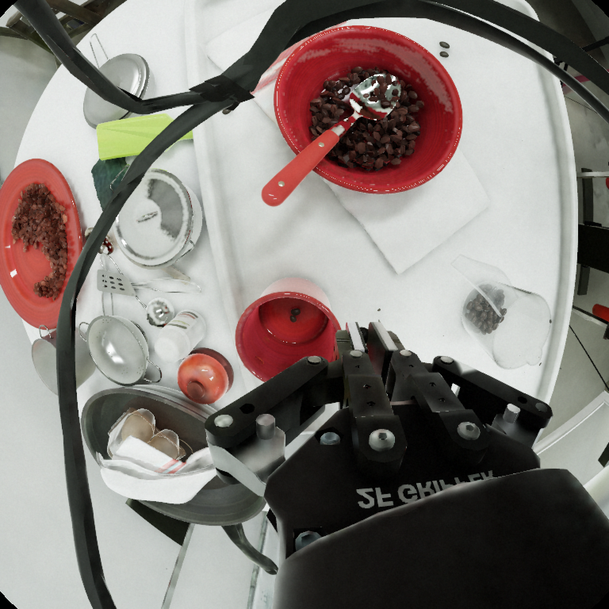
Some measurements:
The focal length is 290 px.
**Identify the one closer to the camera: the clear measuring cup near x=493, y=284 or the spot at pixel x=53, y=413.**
the clear measuring cup near x=493, y=284

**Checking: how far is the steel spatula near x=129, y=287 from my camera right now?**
305 millimetres

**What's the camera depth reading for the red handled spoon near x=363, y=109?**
227 millimetres

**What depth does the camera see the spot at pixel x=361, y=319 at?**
314 millimetres

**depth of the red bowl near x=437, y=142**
215 millimetres

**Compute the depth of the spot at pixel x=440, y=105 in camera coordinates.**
201 millimetres

